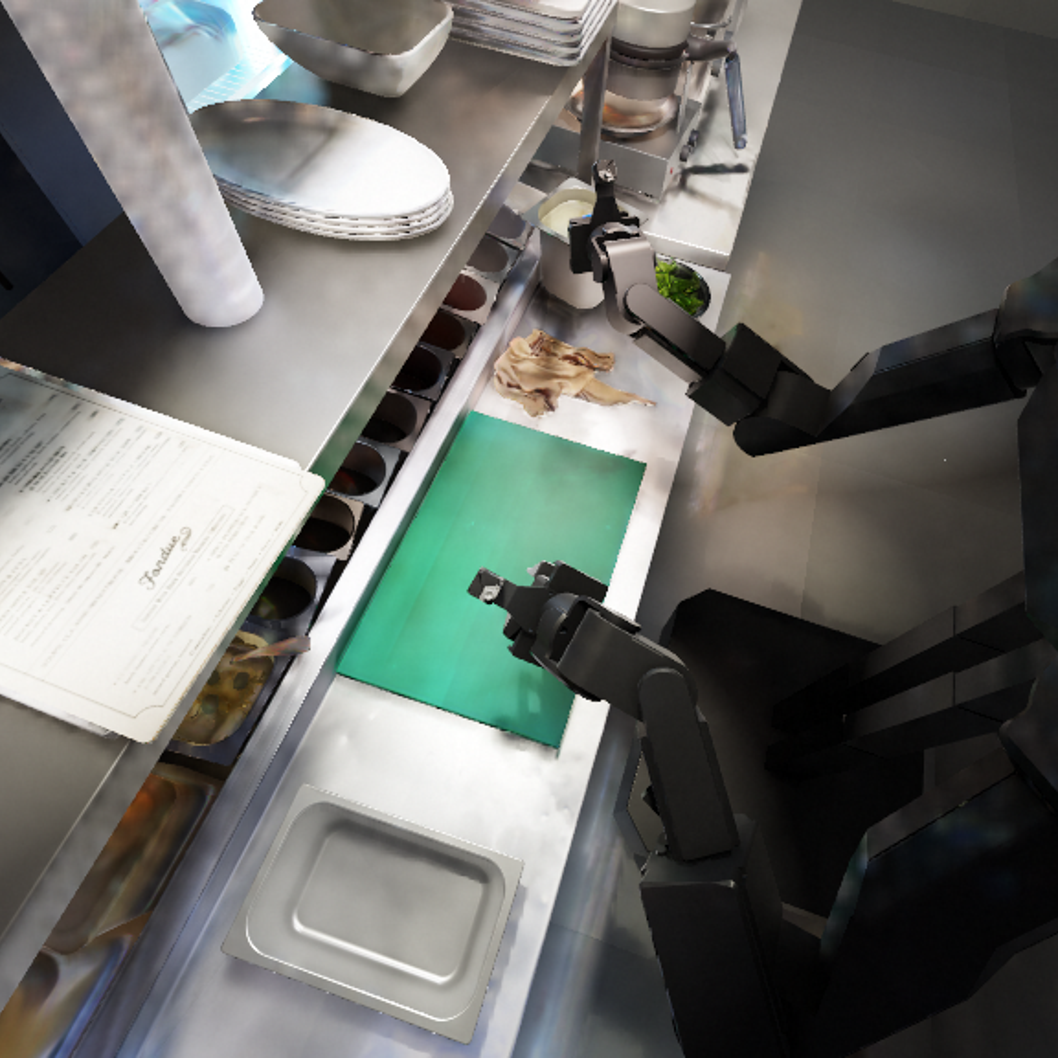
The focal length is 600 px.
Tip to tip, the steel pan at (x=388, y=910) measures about 26.0 centimetres.
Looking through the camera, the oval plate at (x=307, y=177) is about 57.4 centimetres away.
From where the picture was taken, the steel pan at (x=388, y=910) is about 66.0 centimetres away.
